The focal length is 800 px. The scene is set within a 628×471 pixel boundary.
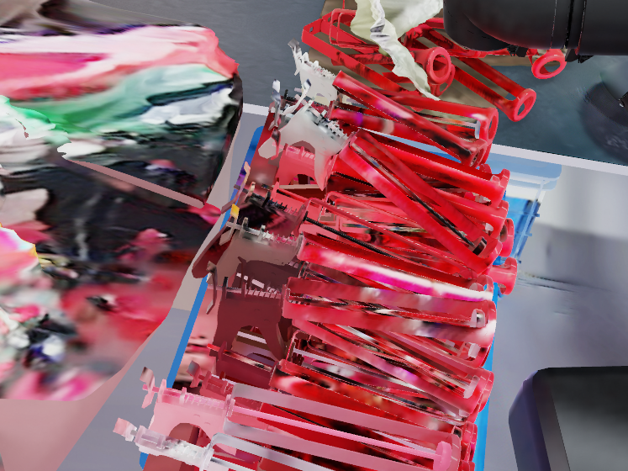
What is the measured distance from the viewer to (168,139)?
1178 millimetres

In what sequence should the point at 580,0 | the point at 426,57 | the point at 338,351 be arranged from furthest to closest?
the point at 426,57
the point at 338,351
the point at 580,0

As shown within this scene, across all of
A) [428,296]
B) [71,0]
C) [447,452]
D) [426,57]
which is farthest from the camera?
[71,0]

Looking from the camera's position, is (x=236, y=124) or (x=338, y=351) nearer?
(x=338, y=351)

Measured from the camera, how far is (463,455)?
2.952 ft

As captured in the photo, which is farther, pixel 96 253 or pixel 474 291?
pixel 96 253

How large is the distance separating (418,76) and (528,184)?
42.0 centimetres

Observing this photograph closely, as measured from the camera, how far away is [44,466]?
40.48 inches

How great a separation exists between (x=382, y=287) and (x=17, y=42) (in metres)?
0.706

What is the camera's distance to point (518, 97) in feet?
4.027

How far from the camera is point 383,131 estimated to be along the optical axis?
3.855ft

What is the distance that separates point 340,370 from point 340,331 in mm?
59

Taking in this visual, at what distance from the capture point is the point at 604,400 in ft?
4.283

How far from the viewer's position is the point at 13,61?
1249 mm

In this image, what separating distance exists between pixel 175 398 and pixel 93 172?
1.520 ft

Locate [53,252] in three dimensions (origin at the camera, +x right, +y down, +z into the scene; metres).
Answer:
(-0.347, 0.023, 1.064)

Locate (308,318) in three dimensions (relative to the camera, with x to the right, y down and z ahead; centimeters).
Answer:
(-0.6, 9.4, 90.7)

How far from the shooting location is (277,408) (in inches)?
34.71

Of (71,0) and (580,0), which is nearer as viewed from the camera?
(580,0)

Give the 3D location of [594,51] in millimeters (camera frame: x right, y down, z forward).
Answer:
(238, -155, 686)

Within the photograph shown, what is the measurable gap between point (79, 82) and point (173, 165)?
0.214m

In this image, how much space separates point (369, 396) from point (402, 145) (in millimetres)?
352

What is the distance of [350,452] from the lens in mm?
800
